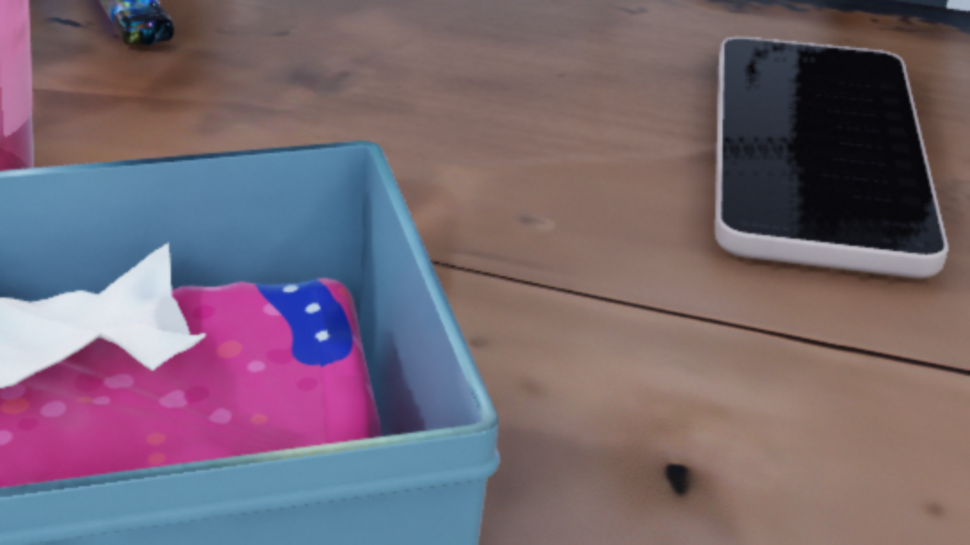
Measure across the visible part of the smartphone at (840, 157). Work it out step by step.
True size ≈ 7.6 cm
Opposite edges: (717, 152), (926, 161)
Size in pixels = √((926 − 717)² + (161 − 152)²) = 209 px
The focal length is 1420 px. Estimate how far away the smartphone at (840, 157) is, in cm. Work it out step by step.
Distance from the camera = focal length × true size ÷ size in pixels = 1420 × 7.6 ÷ 209 = 51.6 cm
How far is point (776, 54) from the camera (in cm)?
59.3
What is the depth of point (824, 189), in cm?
49.8
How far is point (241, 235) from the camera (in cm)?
37.3
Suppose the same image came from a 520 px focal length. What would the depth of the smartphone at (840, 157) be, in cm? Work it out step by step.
Distance from the camera = focal length × true size ÷ size in pixels = 520 × 7.6 ÷ 209 = 18.9 cm
